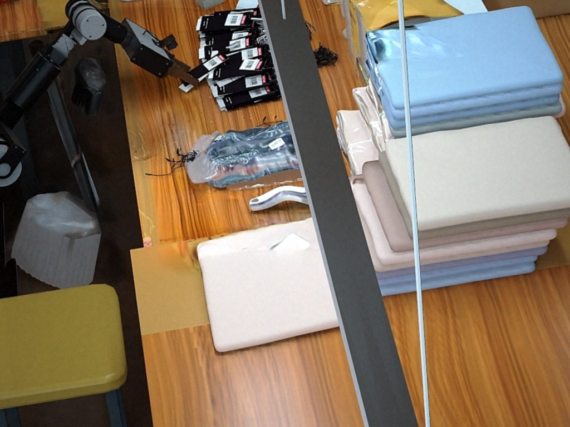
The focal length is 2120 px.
Need to know the nearer one: the black tag at (205,68) or pixel (426,199).
Pixel (426,199)
Need the farther of pixel (200,68) and pixel (408,378) from the camera.
Pixel (200,68)
Estimate the distance from the camera to the folded shirts at (501,243). A rough figure will do.
About 3.8 meters
Pixel (220,355) — depth? A rough figure will do.
About 3.8 meters
